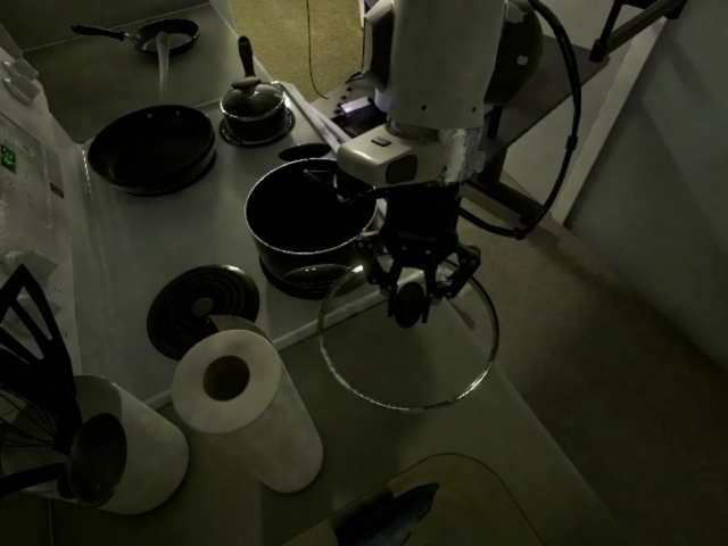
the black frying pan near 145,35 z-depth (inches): 51.2
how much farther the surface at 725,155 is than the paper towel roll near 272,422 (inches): 35.9
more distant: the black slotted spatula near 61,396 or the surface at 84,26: surface at 84,26
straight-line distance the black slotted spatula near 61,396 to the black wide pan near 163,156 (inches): 26.6
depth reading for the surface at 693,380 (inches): 60.6
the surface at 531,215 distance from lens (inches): 74.8
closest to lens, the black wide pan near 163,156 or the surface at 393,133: surface at 393,133
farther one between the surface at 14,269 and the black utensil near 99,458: surface at 14,269
